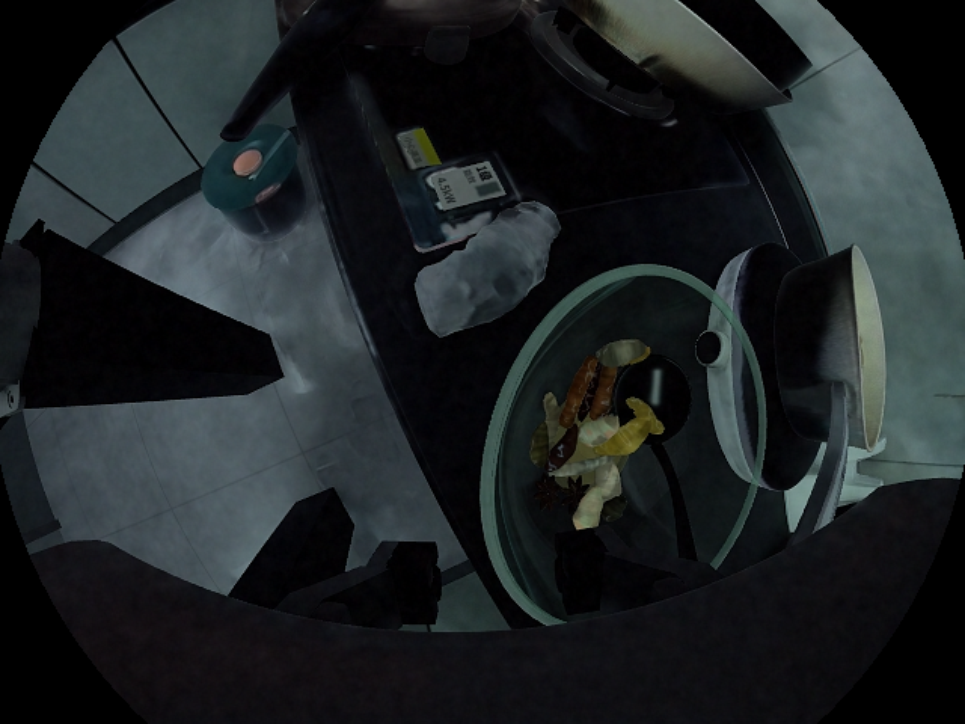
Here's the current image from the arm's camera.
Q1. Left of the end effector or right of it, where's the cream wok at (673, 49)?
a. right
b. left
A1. a

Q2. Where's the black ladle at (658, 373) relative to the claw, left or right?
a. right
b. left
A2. a

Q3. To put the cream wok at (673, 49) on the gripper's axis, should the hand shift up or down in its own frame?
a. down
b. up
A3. b

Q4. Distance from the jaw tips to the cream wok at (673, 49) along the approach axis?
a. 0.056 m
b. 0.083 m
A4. a

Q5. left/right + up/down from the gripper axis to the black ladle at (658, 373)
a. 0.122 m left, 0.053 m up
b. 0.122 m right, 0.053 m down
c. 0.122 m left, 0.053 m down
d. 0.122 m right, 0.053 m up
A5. d

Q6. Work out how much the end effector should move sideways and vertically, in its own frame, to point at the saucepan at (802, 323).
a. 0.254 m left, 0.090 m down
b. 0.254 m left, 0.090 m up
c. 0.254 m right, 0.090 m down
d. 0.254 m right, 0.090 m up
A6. d

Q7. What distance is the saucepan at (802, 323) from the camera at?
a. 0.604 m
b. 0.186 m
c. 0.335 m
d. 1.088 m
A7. b

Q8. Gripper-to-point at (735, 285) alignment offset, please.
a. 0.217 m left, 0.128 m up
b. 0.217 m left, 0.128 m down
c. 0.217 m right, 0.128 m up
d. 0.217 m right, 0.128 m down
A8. c

